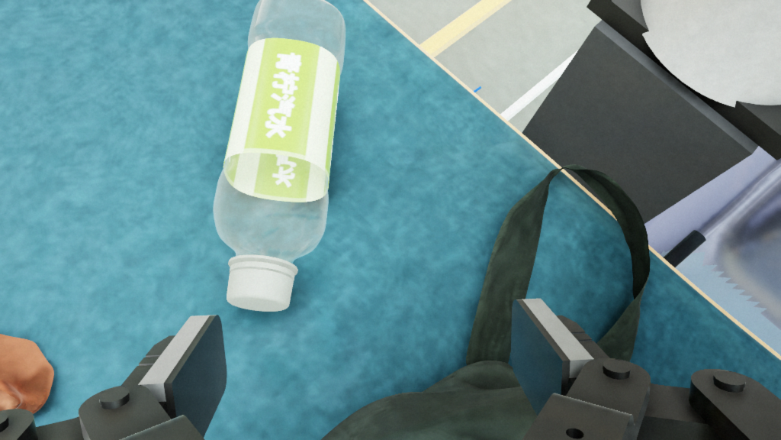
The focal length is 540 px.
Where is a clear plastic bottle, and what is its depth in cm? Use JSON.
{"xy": [296, 159], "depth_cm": 25.9}
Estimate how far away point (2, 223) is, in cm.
28.2
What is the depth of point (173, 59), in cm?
33.3
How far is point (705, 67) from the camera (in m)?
0.36
